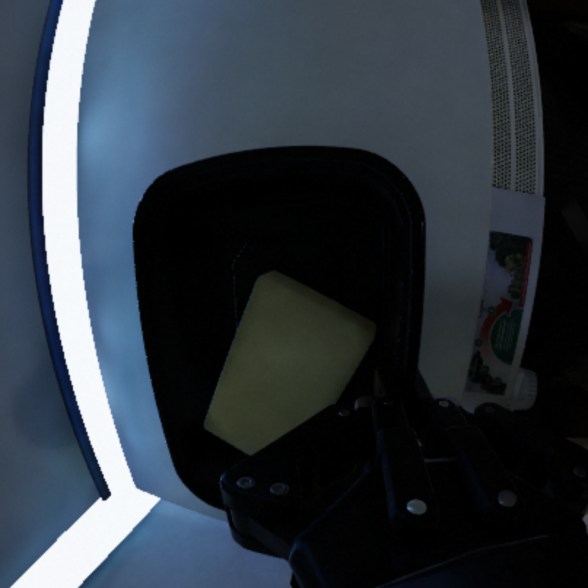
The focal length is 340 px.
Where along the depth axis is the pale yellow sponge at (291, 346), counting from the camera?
I'd say 7.0 inches.
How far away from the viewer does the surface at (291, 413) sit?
Roughly 7.3 inches from the viewpoint.
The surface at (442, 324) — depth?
The depth is 8.7 inches.
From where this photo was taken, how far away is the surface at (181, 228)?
I'd say 7.7 inches.
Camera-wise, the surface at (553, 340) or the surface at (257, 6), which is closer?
That would be the surface at (257, 6).
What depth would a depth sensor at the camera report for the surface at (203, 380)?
Depth: 8.8 inches.
